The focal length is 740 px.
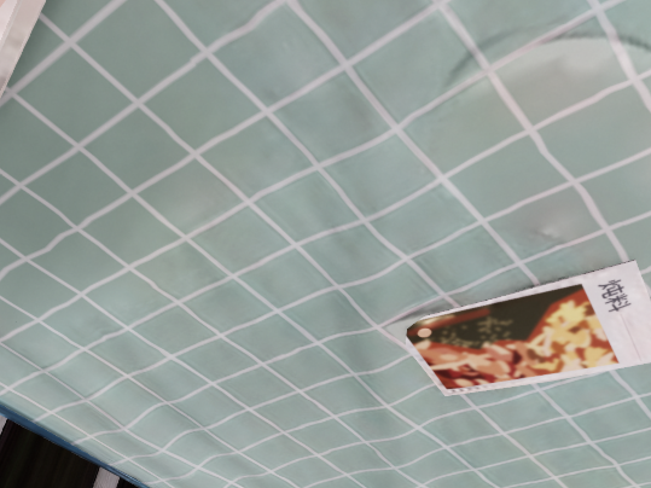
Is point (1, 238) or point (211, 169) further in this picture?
point (1, 238)

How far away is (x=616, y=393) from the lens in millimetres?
475

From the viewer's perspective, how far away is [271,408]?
1.745 feet

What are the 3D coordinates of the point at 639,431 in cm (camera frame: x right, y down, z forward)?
(21.4, 12.8, 50.3)

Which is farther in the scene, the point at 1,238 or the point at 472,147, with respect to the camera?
the point at 1,238

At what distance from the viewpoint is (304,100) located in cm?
32.8

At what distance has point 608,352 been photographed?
17.28 inches

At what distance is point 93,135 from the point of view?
0.357 meters

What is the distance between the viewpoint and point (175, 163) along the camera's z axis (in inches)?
14.39

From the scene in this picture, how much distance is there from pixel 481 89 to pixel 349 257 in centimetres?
12.2

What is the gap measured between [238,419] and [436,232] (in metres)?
0.247

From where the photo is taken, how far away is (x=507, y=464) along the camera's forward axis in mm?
557

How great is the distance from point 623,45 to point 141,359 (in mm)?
354

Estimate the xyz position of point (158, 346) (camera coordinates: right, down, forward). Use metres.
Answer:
(-0.110, 0.067, 0.485)

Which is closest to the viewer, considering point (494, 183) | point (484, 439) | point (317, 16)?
point (317, 16)

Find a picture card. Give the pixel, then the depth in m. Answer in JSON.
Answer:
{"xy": [534, 349], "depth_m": 0.444}

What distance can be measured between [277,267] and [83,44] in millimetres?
160

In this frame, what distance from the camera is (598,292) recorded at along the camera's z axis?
0.401 metres
